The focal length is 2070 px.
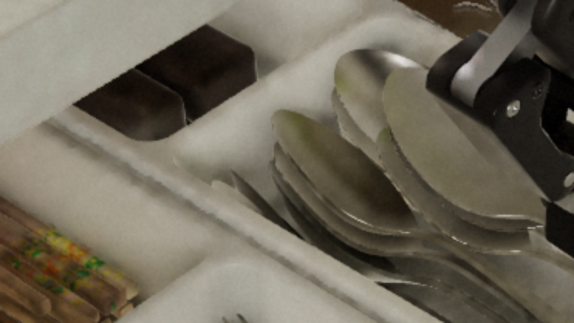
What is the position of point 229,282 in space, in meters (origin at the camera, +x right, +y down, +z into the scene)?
(-0.018, 0.038, 0.659)

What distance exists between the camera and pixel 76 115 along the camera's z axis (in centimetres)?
72.1

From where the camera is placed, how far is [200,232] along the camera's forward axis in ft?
2.194

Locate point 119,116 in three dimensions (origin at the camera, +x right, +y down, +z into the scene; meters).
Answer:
(-0.061, -0.016, 0.763)

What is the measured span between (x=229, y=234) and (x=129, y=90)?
0.418 ft

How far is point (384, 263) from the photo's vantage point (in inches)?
28.33

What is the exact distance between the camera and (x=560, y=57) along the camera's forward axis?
58.1cm

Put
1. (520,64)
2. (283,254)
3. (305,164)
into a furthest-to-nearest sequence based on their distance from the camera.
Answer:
(305,164) > (283,254) > (520,64)

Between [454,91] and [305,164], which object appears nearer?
[454,91]

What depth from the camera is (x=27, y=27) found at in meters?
0.570

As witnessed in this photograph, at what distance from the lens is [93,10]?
586mm

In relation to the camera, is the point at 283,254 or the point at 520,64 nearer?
the point at 520,64

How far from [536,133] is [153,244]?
16.2 centimetres

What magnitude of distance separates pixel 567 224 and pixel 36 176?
194 mm

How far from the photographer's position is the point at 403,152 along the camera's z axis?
0.697 metres

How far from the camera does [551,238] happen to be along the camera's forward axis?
65.7 cm

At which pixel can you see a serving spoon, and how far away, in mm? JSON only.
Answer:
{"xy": [427, 2], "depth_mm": 758}

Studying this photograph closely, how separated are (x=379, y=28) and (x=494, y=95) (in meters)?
0.199
